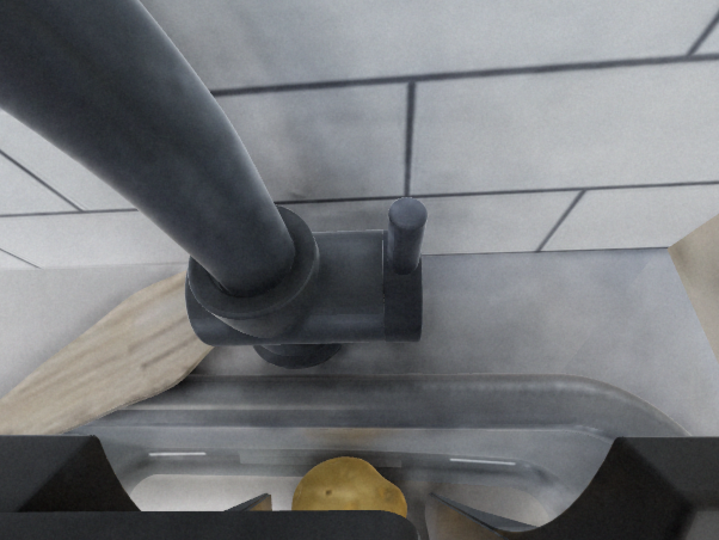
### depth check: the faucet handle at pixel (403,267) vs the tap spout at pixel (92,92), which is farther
the faucet handle

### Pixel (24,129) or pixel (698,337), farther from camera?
pixel (698,337)

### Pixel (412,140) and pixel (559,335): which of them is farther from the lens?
pixel (559,335)

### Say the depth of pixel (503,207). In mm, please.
around 104 mm

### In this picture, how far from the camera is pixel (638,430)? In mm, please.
around 98 mm

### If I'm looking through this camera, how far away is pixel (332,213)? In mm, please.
around 108 mm

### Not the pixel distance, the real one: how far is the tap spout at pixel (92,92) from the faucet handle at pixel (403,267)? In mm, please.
around 63 mm

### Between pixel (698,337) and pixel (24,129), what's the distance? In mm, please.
around 191 mm

